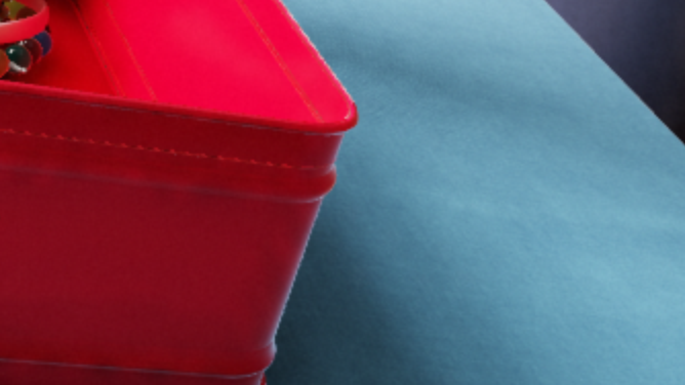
So how far away from us is the spot at [195, 127] in this picture? A rough figure will do. 33 centimeters.
So how far away from us is the silver bangle at [7, 29] in this picture? A rough figure will do. 47 centimeters.
So how far away from us is the spot at [267, 50] in this picture? A rough figure will do. 40 centimeters.
